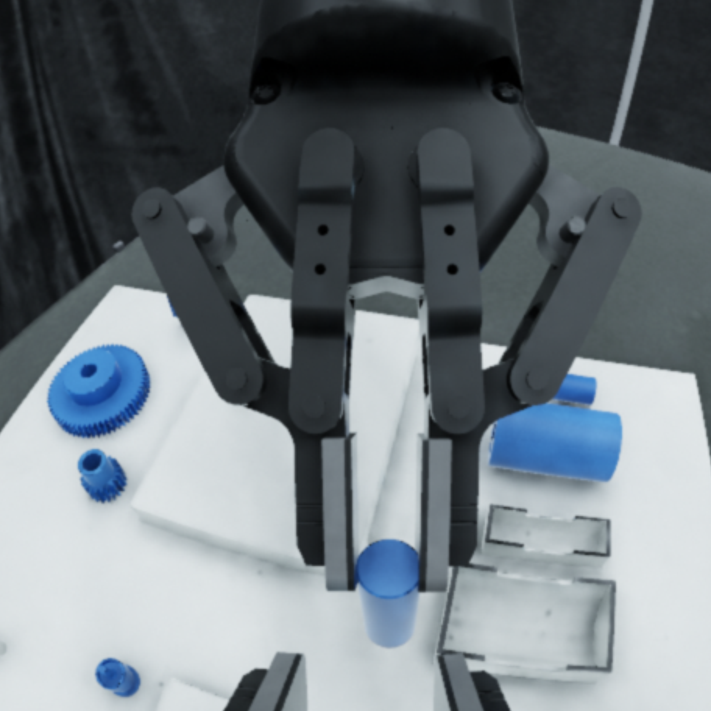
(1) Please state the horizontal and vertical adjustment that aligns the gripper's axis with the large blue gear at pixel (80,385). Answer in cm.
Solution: Left: 15.9 cm / up: 7.6 cm.
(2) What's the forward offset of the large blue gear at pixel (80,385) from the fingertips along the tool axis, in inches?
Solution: 5.6 in.
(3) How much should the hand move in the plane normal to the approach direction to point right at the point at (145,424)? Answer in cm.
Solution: Left: 12.3 cm / up: 5.7 cm.
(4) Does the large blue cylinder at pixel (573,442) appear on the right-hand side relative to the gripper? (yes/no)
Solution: Yes.
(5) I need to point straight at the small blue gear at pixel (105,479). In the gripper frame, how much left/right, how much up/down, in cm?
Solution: Left: 12.8 cm / up: 3.2 cm.
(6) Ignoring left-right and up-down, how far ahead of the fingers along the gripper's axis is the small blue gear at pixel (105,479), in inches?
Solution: 4.5 in.
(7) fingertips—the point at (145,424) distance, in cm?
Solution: 20.4 cm.
